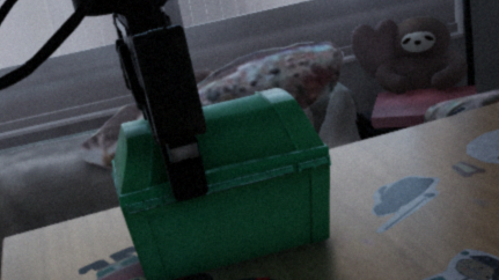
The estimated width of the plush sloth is 0.27 m.
